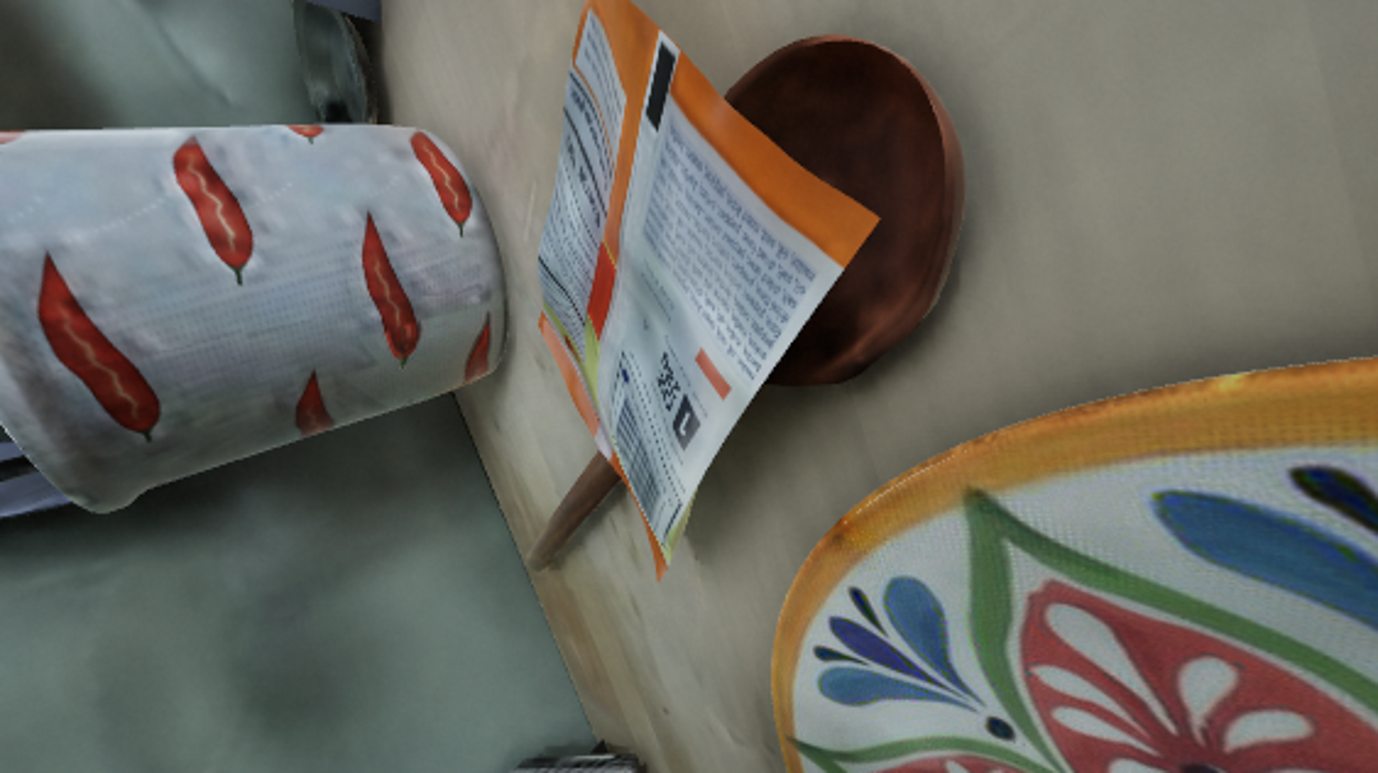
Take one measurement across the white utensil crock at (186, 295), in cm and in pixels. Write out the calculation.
Physical span ≈ 13.2 cm
Endpoints: (184, 476), (188, 127)
Span in the image = √((188 - 184)² + (476 - 127)²) = 349 px
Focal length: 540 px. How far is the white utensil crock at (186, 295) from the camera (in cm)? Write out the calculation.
Depth = focal length · physical span / span in the image = 540 · 13.2 / 349 = 20.4 cm
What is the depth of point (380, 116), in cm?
30.6
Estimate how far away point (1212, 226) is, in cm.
8.5
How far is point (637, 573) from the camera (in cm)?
26.7
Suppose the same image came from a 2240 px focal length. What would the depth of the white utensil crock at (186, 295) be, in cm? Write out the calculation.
Depth = focal length · physical span / span in the image = 2240 · 13.2 / 349 = 84.7 cm
